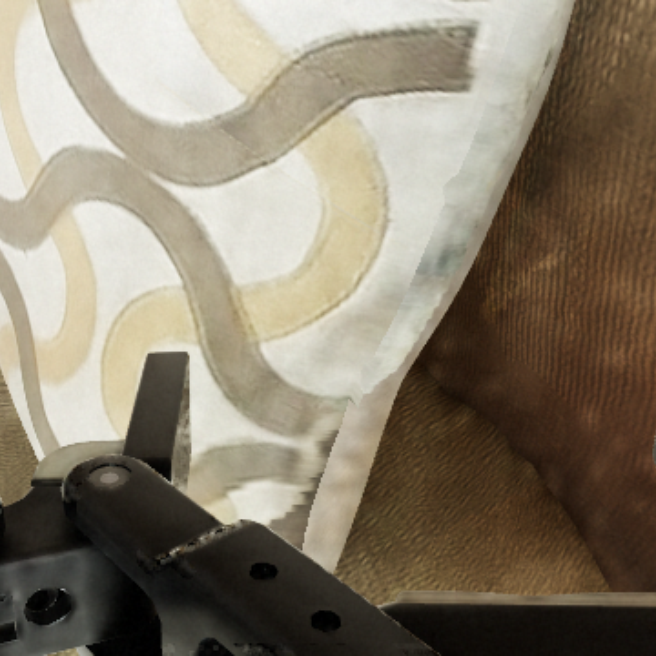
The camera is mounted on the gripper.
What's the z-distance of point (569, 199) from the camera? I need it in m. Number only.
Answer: 0.317
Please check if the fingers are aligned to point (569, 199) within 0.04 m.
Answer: No
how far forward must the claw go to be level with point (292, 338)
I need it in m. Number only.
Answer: 0.134
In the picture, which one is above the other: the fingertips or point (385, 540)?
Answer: The fingertips
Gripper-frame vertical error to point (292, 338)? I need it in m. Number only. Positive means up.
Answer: -0.053
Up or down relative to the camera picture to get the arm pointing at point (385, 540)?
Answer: down
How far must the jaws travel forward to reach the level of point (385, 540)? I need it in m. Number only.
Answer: 0.197
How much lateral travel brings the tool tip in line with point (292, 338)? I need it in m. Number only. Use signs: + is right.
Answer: -0.017
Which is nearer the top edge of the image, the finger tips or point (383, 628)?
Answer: The finger tips
